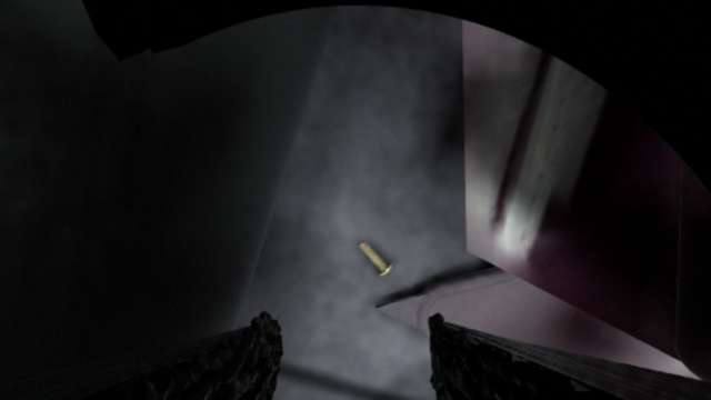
1. Guess how far the screw at pixel (x=363, y=247) is from the lens. (Unit: cm)
The camera is 20.7 cm from the screw at pixel (x=363, y=247).
2. Camera-wise, point (x=29, y=60) or point (x=372, y=345), which is closer?
Going with point (x=29, y=60).
3. Please tell me the depth of point (x=219, y=78) as seen from the camera. (Unit: cm)
Roughly 9.6 cm from the viewpoint.
4. Checking: how far is point (x=606, y=270) from the screw at pixel (x=363, y=247), in cm?
Looks like 13.1 cm.
